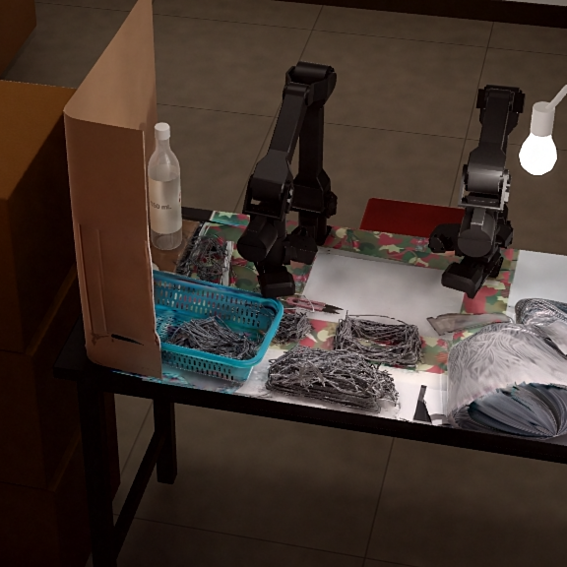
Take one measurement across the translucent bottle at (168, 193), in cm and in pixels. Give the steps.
Real span ≈ 6.3 cm
Endpoints: (148, 194), (181, 193)
Span in the image = √((181 - 148)² + (194 - 193)²) = 33 px
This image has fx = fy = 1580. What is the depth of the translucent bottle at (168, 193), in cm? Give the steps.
Depth = focal length × real span / span in the image = 1580 × 6.3 / 33 = 301.6 cm
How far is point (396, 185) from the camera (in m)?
4.67
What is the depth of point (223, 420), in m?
3.86
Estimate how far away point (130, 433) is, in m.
3.83
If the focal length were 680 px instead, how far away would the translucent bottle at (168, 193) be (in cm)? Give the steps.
Depth = focal length × real span / span in the image = 680 × 6.3 / 33 = 129.8 cm
